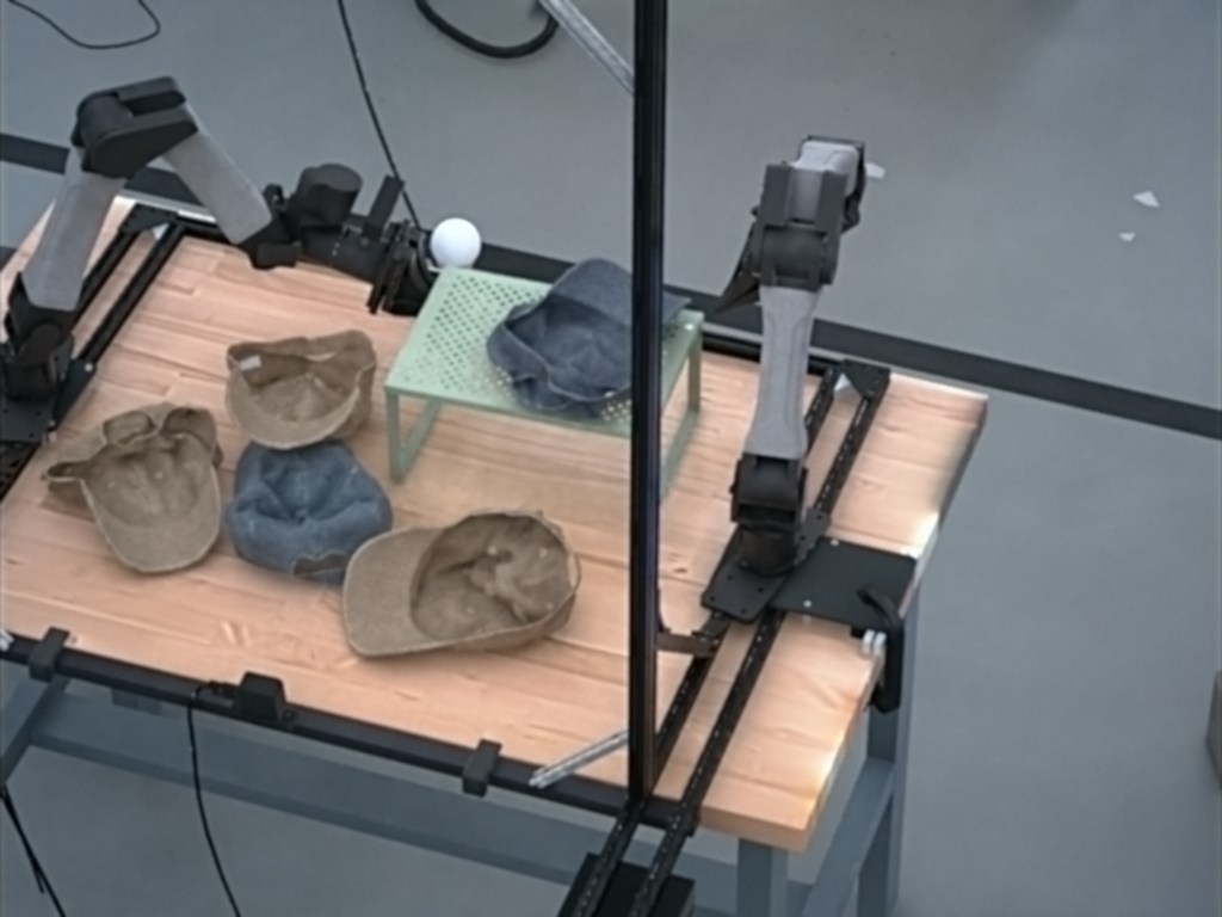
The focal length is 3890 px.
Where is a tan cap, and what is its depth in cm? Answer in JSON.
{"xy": [423, 595], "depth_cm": 444.4}
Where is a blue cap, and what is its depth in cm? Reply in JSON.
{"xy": [559, 351], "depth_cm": 447.1}
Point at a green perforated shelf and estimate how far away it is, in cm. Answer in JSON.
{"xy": [418, 338], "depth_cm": 454.9}
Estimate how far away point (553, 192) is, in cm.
637.1
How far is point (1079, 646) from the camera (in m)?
5.588
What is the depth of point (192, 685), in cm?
434.3
